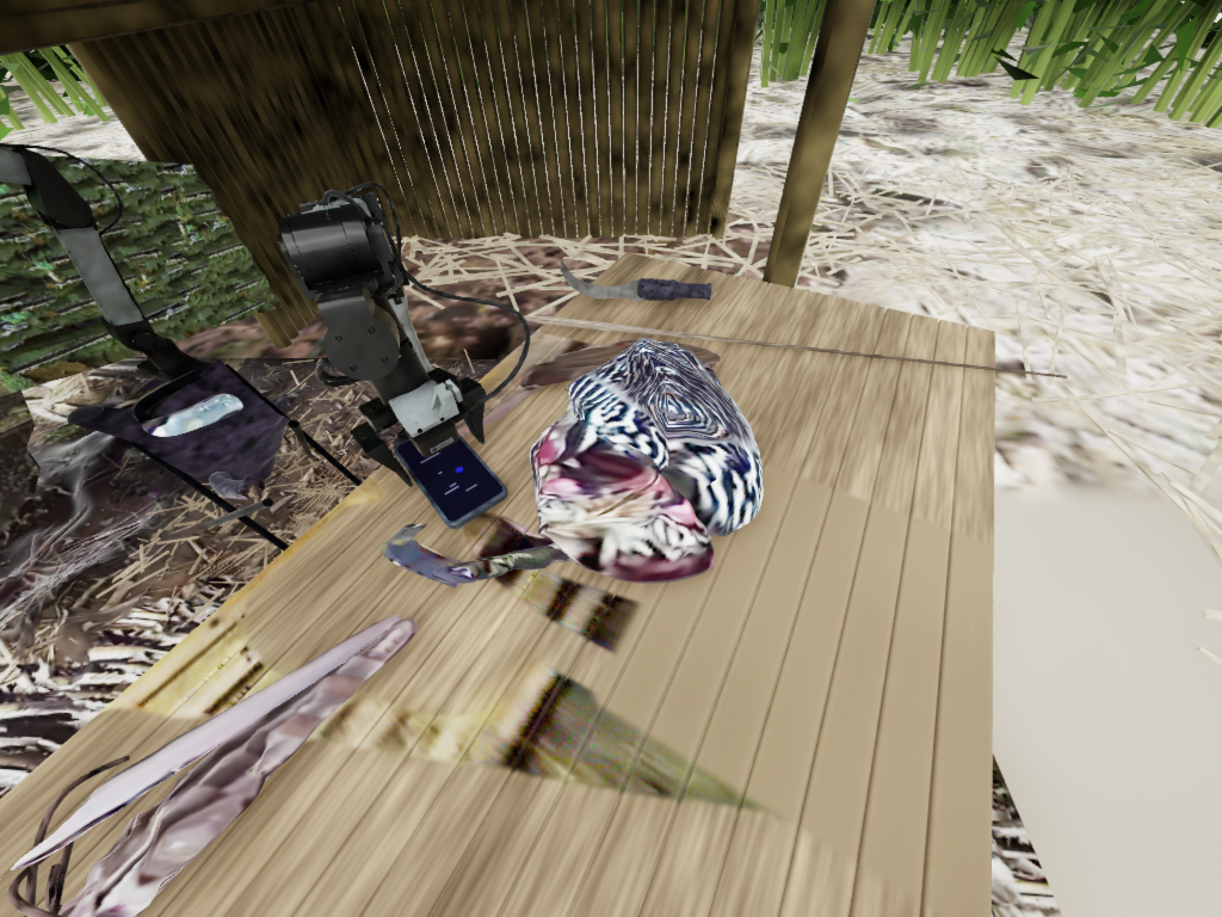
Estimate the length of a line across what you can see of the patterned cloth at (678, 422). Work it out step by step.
Physical span: about 23.1 cm
Opposite edges: (608, 360), (762, 497)
Span in the image = sqrt((762 - 608)^2 + (497 - 360)^2) = 206 px
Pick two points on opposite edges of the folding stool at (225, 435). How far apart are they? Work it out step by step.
Physical span: about 28.1 cm
Opposite edges: (188, 484), (260, 392)
Span in the image = sqrt((260 - 188)^2 + (484 - 392)^2) = 117 px
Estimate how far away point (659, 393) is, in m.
0.46
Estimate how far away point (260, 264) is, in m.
1.68
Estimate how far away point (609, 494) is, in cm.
42.8
